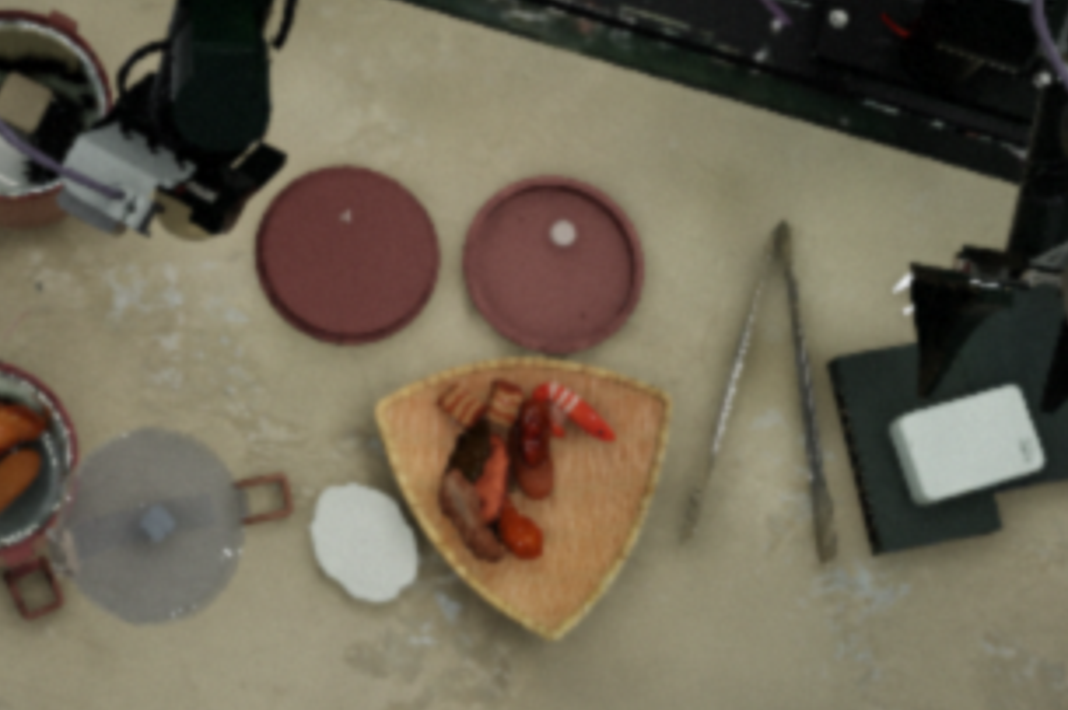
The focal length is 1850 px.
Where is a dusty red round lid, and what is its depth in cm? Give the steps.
Pixel: (362, 229)
Edge pixels: (255, 255), (441, 255)
Size in the image = 441 - 255 = 186 px
Physical size ≈ 14.3 cm
Distance = focal length × physical size / size in the image = 1850 × 14.3 / 186 = 142.2 cm
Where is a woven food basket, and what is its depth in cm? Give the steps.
Pixel: (586, 540)
Edge pixels: (382, 439), (640, 525)
Size in the image = √((640 - 382)² + (525 - 439)²) = 272 px
Physical size ≈ 20.5 cm
Distance = focal length × physical size / size in the image = 1850 × 20.5 / 272 = 139.4 cm
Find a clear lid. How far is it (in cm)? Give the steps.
Pixel: (173, 554)
Edge pixels: (85, 601), (216, 452)
Size in the image = √((216 - 85)² + (601 - 452)²) = 198 px
Physical size ≈ 15.0 cm
Distance = focal length × physical size / size in the image = 1850 × 15.0 / 198 = 140.2 cm
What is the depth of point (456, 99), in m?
1.47
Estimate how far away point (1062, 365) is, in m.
1.21
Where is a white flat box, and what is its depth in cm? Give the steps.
Pixel: (982, 424)
Edge pixels: (900, 464), (1032, 425)
Size in the image = √((1032 - 900)² + (464 - 425)²) = 138 px
Physical size ≈ 10.8 cm
Distance = focal length × physical size / size in the image = 1850 × 10.8 / 138 = 144.8 cm
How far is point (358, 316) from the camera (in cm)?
141.4
